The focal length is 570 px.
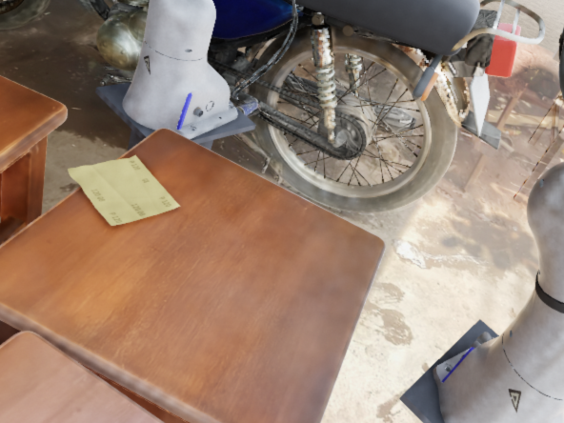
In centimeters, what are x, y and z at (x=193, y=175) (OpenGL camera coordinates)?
(-12.9, 5.4, -85.7)

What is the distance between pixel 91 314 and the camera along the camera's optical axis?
2.075 feet

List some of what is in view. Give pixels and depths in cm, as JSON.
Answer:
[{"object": "blue motorcycle", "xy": [402, 31], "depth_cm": 117.5}, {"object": "yellow sandpaper sheet", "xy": [129, 200], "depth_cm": 77.5}]

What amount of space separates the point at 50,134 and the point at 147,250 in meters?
1.00

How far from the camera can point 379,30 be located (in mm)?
1193

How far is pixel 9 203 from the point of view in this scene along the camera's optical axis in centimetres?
95.3

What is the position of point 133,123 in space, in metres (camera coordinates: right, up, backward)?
(-0.263, 0.159, -1.042)

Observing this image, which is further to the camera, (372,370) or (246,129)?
(372,370)

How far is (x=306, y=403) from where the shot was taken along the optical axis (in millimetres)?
628

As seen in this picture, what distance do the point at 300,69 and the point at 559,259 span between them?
6.249ft

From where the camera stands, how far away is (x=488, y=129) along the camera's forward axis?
138.0 cm

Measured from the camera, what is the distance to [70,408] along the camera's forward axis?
55.6 cm

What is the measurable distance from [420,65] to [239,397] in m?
0.92

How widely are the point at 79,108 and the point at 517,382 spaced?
1446 millimetres

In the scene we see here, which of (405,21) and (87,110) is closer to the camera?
(405,21)

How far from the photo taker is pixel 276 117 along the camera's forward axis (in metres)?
1.49

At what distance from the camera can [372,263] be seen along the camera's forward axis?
2.730 ft
